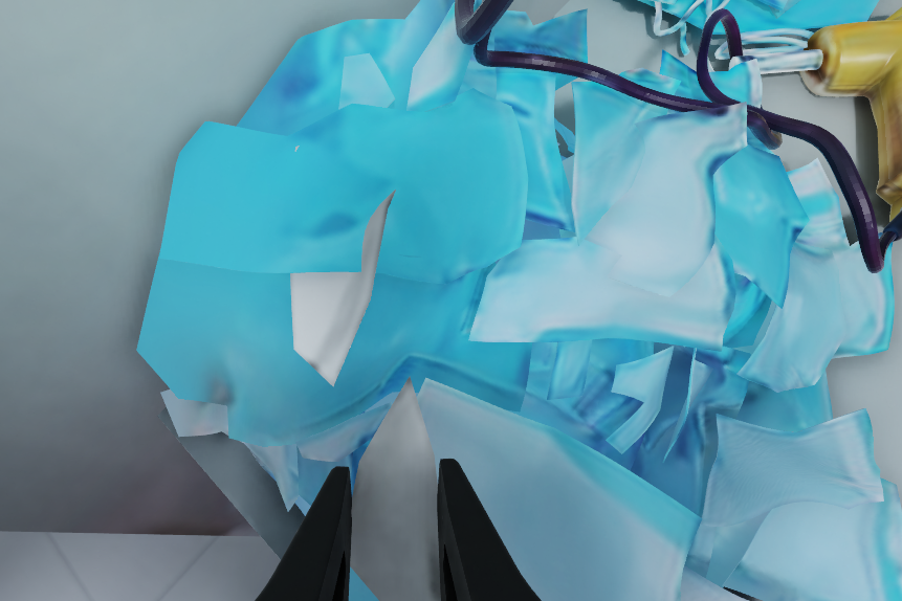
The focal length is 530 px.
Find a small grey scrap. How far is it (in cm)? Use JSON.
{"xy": [404, 516], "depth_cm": 10.9}
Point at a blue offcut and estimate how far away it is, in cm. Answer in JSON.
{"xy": [466, 172], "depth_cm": 14.9}
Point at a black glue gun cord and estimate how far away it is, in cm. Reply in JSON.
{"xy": [476, 25], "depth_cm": 10.3}
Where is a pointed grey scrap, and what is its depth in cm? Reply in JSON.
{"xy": [334, 326], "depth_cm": 13.8}
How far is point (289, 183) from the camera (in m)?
0.154
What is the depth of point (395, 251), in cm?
14.3
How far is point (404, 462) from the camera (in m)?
0.112
